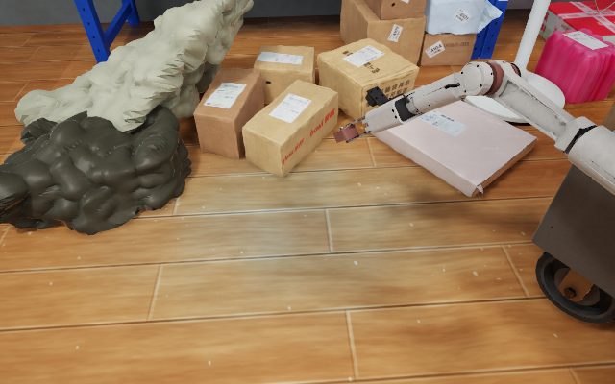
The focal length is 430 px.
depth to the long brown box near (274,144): 114 cm
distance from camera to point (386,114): 71 cm
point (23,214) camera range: 104 cm
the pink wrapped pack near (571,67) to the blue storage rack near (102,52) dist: 166 cm
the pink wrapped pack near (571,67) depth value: 143 cm
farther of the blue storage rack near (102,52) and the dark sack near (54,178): the blue storage rack
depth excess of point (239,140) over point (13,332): 37 cm
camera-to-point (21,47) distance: 184 cm
